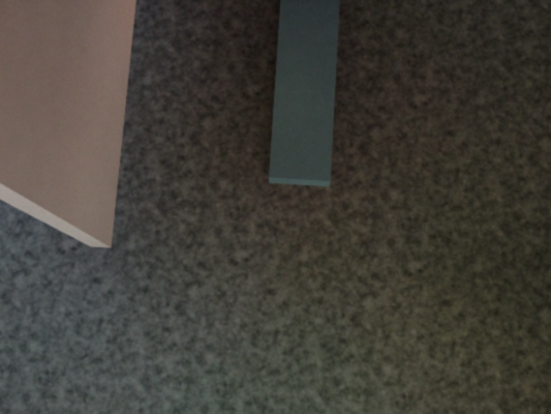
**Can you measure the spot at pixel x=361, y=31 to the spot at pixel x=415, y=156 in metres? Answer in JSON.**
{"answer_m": 0.17}

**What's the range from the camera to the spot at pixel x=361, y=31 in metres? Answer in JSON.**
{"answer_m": 0.91}

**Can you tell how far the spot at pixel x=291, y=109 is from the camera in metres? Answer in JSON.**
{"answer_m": 0.87}

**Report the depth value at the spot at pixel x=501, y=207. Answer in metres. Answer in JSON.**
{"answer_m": 0.88}

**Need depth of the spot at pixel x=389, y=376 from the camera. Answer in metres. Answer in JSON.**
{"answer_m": 0.84}

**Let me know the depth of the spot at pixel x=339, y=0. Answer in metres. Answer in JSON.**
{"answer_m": 0.89}

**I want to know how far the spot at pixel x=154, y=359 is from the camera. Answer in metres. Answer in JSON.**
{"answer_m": 0.84}

